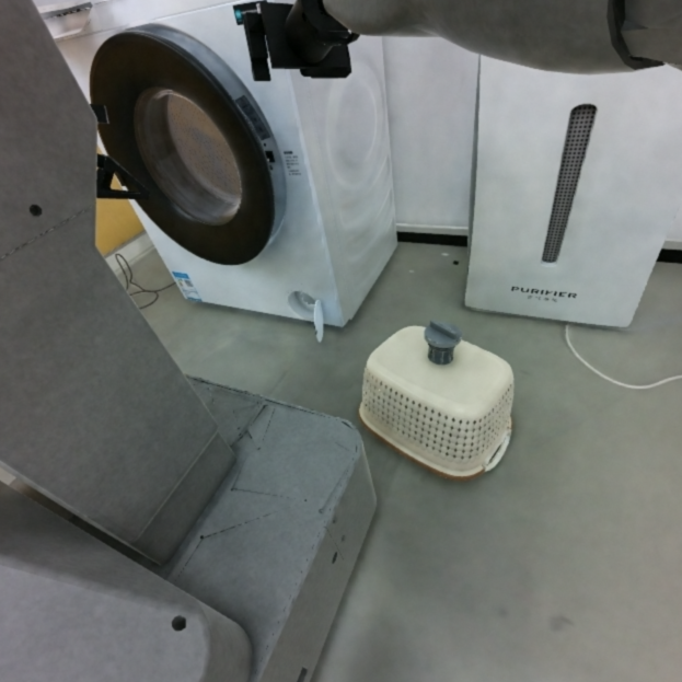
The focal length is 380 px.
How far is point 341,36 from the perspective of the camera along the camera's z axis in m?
0.413

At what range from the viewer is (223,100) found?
0.673 m

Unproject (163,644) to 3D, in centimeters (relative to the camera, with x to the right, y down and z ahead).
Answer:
(-13.9, 23.8, 29.8)

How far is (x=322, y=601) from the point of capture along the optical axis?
49.2 cm

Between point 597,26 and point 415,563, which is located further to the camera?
point 415,563

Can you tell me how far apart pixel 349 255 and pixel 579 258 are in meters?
0.523

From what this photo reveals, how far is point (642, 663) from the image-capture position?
1.638 feet

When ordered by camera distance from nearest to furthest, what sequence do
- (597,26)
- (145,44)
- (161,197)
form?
(597,26), (145,44), (161,197)

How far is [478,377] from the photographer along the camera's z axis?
0.677 m

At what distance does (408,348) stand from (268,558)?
17.63 inches

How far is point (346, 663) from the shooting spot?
0.552 m

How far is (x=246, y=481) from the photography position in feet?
1.726

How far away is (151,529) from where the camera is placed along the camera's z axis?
43.2 centimetres

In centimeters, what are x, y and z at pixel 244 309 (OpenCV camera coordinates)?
(-31.2, -10.2, 124.0)

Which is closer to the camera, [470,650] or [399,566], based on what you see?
[470,650]

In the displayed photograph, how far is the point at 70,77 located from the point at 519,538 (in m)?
0.795

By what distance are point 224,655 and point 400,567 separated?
0.375 metres

